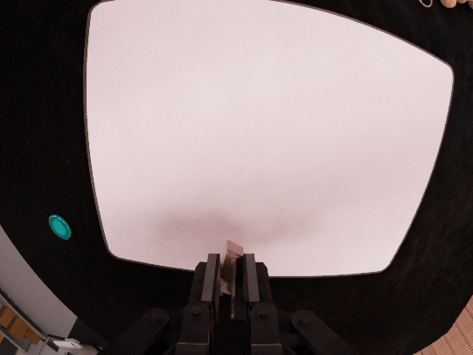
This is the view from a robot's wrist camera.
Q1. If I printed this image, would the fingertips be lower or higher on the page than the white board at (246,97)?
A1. The fingertips are lower in the image.

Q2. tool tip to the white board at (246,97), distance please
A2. The fingertips are 0.109 m from the white board at (246,97).

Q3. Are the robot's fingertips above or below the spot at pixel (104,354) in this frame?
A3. In the frame, the robot's fingertips are above the spot at pixel (104,354).

